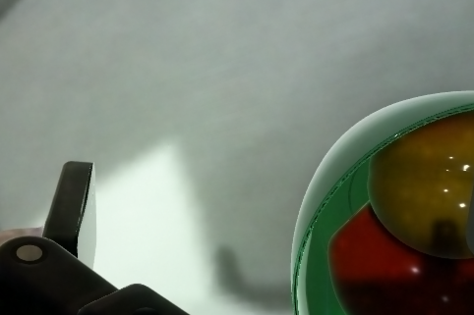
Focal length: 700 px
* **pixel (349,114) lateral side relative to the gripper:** right
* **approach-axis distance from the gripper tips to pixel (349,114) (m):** 0.167
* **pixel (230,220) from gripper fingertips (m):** 0.197
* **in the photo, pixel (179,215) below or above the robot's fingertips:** below
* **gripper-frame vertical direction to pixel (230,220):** down
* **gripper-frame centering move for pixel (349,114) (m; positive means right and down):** 0.066, 0.048
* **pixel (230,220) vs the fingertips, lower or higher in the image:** lower
